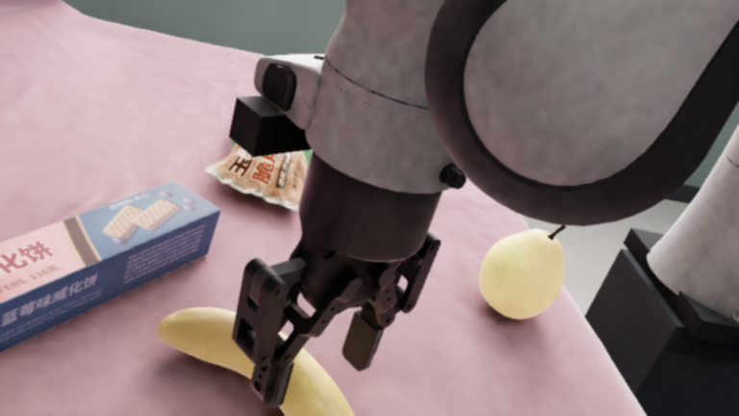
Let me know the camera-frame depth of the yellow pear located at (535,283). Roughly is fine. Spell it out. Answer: sixty-two centimetres
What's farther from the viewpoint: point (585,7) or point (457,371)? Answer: point (457,371)
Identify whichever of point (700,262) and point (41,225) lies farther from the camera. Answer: point (700,262)
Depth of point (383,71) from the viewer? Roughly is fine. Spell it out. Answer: thirty-four centimetres
